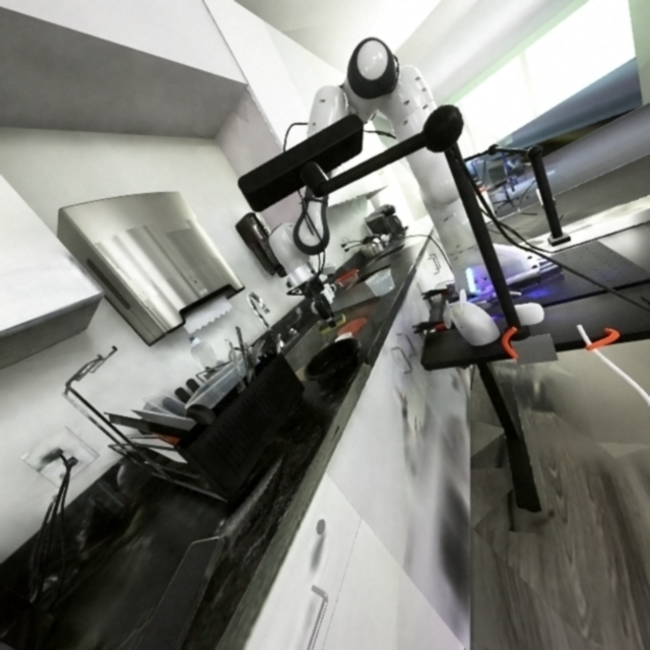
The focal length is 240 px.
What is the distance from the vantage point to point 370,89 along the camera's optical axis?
56.0 cm

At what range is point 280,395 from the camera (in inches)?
20.01

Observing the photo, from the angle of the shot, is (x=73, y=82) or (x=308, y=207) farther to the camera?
(x=73, y=82)

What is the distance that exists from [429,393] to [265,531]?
2.516 ft

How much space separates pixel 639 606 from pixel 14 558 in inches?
58.57

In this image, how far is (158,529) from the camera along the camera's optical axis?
1.613 feet

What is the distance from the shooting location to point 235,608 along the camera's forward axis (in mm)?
290

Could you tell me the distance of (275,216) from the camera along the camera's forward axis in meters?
1.319

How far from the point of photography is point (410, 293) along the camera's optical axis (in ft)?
3.550

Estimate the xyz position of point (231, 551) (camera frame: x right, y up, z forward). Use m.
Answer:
(-0.140, -0.339, 0.359)

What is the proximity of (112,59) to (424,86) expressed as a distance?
86.5 centimetres

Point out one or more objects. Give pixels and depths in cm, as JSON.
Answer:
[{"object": "black dish rack", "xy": [175, 474], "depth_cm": 61.2}, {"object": "black round pan", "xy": [335, 355], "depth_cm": 73.1}]

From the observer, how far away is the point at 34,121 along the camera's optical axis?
707mm

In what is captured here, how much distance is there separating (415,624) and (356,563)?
0.270 meters

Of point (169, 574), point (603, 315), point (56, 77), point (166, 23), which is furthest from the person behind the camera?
point (166, 23)

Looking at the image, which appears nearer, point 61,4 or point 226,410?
point 226,410

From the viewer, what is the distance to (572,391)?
1135 millimetres

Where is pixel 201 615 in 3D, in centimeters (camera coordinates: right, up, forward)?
(-15.6, -36.8, 30.3)
